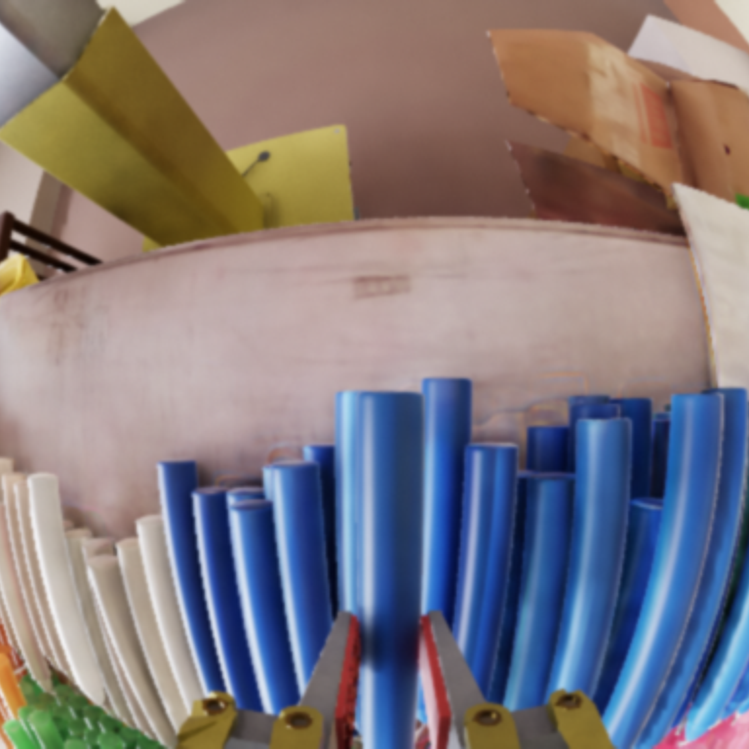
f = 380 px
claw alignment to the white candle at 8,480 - left by 31.1 cm, up by 1.9 cm
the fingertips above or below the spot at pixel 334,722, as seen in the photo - above
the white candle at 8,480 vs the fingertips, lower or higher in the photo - higher
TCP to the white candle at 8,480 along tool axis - 7.9 cm
